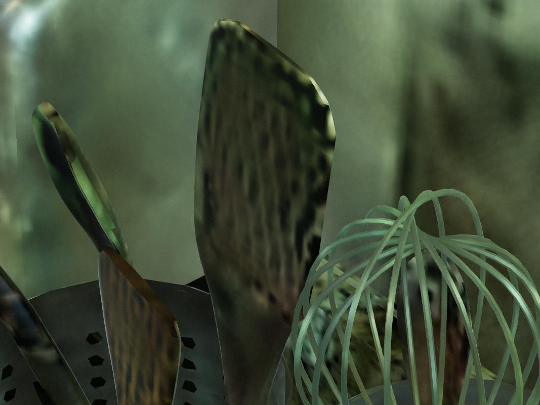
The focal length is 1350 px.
the whisk located at 461,243 or the brown spatula located at 263,233 nearer camera: the whisk
camera depth of point 200,252: 468 millimeters
depth order point 147,322 vs the dark pasta server located at 54,380 - farther: the dark pasta server located at 54,380
